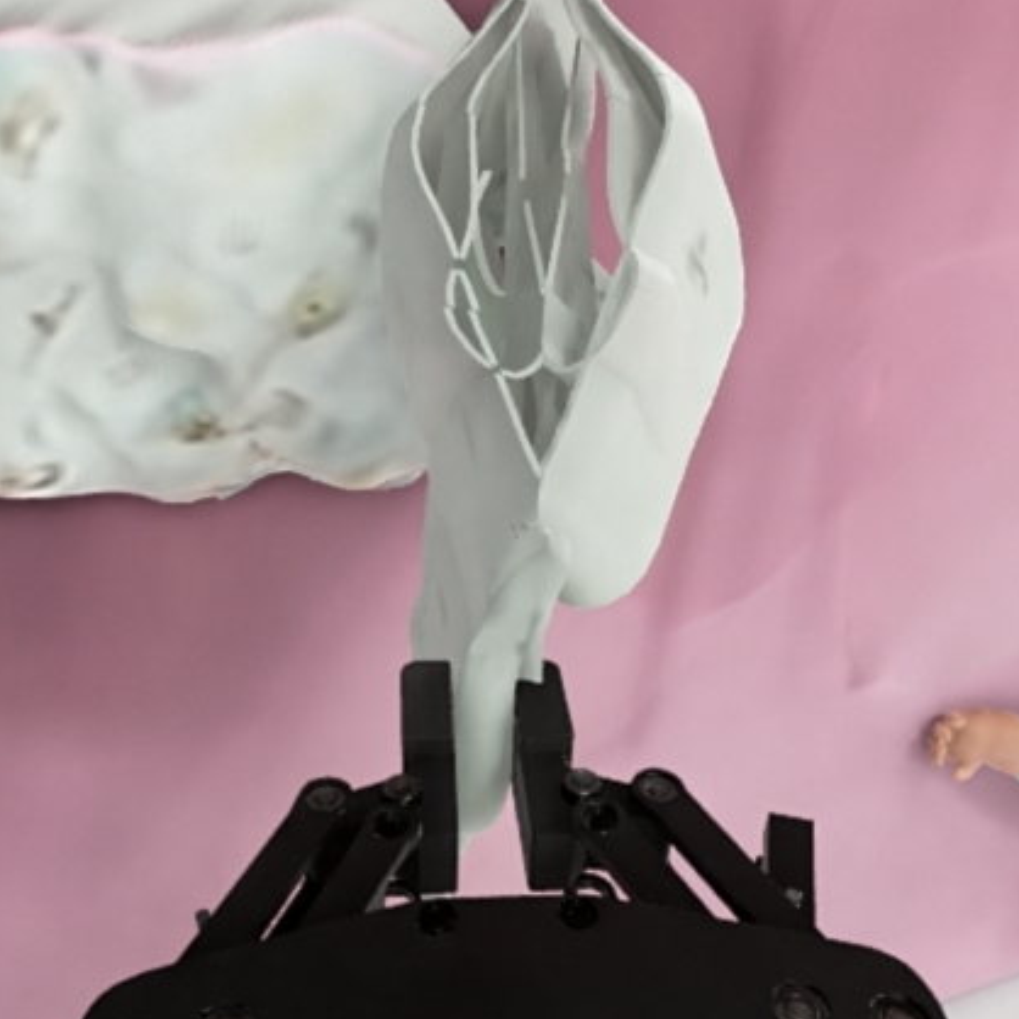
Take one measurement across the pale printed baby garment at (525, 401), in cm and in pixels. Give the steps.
Actual size ≈ 5.8 cm
Edges: (412, 410), (716, 386)
Size in pixels = √((716 − 412)² + (410 − 386)²) = 305 px
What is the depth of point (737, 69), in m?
0.34
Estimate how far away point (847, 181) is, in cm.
38.3
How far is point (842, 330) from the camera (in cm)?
42.2
